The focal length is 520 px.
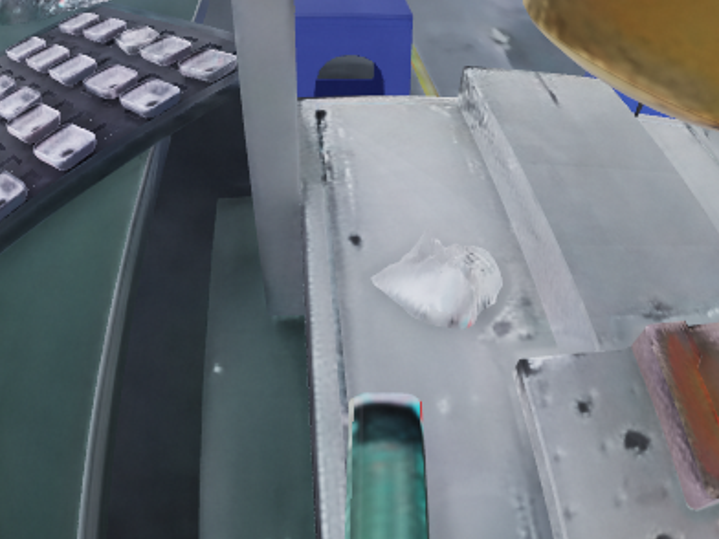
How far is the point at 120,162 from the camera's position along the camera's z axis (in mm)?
328

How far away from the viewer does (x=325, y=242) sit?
26.9 centimetres

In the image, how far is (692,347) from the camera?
172 millimetres

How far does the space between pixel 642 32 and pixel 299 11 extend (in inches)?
43.14

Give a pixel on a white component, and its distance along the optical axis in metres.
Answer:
[50, 147], 0.322 metres

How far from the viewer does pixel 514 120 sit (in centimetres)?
30.5

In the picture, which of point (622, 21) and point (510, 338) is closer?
point (622, 21)

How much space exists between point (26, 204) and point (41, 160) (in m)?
0.05

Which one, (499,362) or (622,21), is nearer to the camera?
(622,21)

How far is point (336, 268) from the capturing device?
258 millimetres

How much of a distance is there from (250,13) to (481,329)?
17.8 centimetres

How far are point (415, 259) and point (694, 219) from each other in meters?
0.17

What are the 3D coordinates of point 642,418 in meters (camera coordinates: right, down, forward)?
(0.103, 0.052, 0.165)

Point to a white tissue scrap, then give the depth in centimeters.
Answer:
[450, 277], 23.4 centimeters

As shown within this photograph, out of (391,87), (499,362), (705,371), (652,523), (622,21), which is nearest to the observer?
(622,21)

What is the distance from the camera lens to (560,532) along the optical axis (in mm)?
140

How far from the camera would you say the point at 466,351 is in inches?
9.08

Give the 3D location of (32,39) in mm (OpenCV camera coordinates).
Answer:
(-343, -253, 446)

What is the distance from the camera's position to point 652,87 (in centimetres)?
7.9
